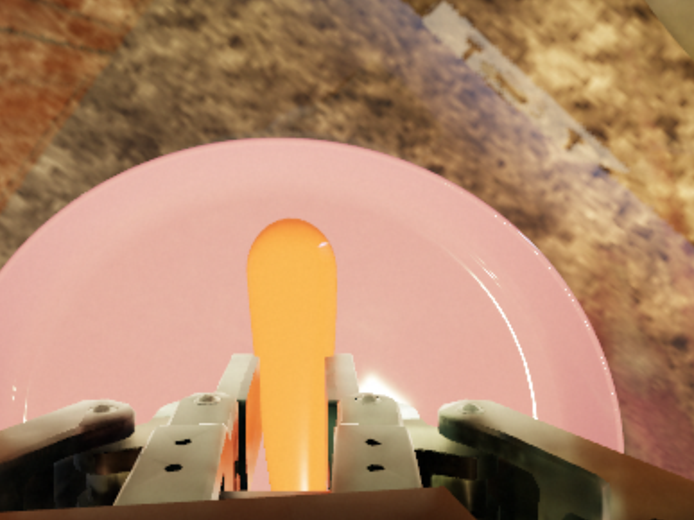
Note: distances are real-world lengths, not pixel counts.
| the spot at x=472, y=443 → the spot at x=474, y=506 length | 0.013 metres |
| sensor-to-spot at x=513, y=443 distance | 0.116 metres |
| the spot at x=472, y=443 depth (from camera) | 0.123 metres |
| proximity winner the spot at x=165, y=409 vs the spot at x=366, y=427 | the spot at x=366, y=427 |
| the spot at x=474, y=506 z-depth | 0.128 metres |
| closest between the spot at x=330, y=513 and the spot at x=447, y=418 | the spot at x=330, y=513 |
